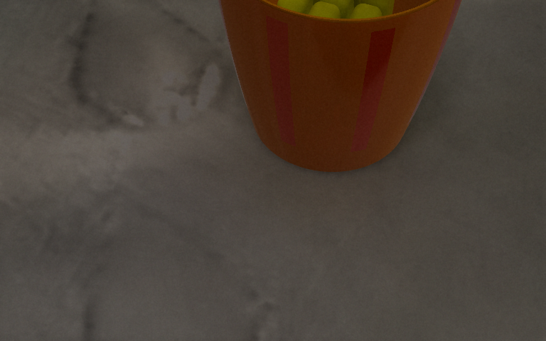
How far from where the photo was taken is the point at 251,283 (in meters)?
0.458

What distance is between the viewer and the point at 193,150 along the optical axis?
49.3cm

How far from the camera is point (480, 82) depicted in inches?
20.33

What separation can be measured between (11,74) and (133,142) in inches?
2.08

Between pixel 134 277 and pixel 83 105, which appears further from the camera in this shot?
pixel 83 105

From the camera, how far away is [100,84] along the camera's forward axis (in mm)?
512

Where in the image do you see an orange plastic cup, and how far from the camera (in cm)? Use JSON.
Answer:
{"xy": [380, 77], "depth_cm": 44.1}

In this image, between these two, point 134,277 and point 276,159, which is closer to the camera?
point 134,277

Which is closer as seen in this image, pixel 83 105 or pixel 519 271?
pixel 519 271

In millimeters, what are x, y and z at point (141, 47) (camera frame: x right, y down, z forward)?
(-45, -42, 524)

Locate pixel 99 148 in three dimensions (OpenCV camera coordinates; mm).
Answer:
(-56, -7, 493)

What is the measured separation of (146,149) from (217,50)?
0.170 feet

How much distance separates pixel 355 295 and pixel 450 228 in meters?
0.040

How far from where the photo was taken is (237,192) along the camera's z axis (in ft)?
1.580

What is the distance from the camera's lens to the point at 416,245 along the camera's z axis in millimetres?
469

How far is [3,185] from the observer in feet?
1.579

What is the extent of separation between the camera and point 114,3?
1.769ft
